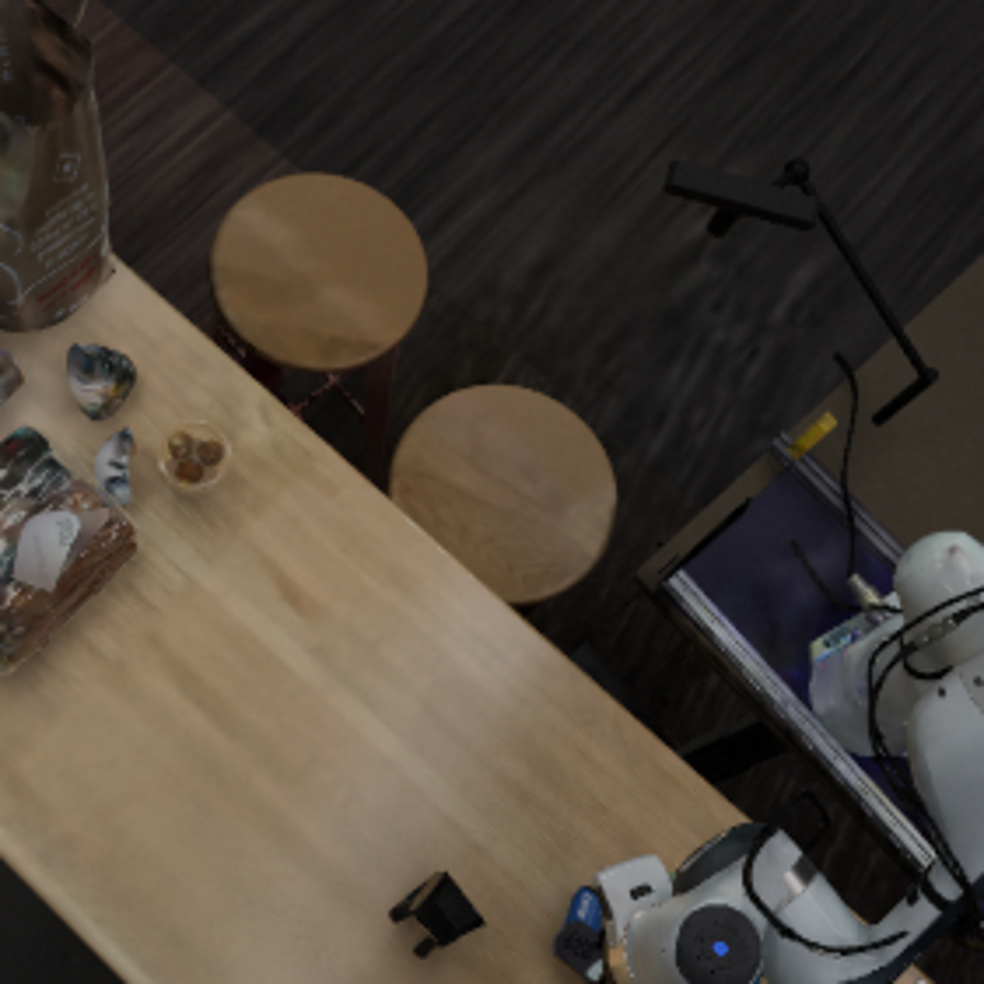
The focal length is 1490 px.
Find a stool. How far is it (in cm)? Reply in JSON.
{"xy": [316, 285], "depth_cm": 225.9}
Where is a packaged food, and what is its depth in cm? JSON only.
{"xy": [40, 516], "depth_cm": 163.5}
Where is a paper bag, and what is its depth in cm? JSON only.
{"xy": [12, 232], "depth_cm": 162.1}
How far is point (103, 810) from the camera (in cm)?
161.7
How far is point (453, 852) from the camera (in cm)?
164.6
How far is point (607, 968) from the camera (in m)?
1.391
